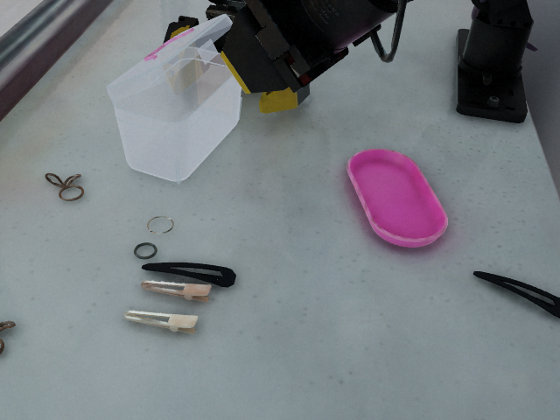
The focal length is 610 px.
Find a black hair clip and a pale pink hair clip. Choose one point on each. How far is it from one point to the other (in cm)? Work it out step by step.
Black hair clip: pixel (226, 277), depth ≈ 43.1 cm
Pale pink hair clip: pixel (189, 290), depth ≈ 41.2 cm
Difference in the image plane ≈ 2.4 cm
Depth difference = 43.1 − 41.2 = 1.9 cm
Straight-line distance = √(difference in the image plane² + depth difference²) = √(2.4² + 1.9²) = 3.1 cm
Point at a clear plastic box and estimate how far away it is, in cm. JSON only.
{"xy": [158, 98], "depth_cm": 55.5}
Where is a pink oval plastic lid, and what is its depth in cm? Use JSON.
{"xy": [395, 176], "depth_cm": 53.4}
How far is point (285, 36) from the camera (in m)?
0.374
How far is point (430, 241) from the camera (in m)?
0.460
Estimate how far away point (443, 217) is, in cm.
48.1
